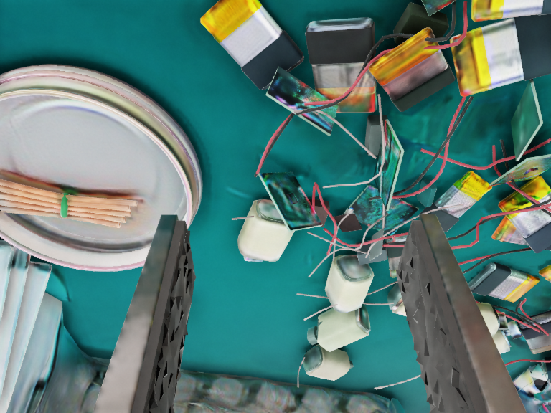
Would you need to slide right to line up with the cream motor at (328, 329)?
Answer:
yep
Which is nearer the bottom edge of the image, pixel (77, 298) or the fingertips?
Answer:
pixel (77, 298)
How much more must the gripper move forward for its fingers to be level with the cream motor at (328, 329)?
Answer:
50 millimetres
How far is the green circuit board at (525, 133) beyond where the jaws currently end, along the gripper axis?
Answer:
49 millimetres
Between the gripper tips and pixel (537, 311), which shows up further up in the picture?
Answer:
the gripper tips
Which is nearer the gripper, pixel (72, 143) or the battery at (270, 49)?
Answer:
the battery at (270, 49)
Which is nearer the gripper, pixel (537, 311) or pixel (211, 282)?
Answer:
pixel (211, 282)
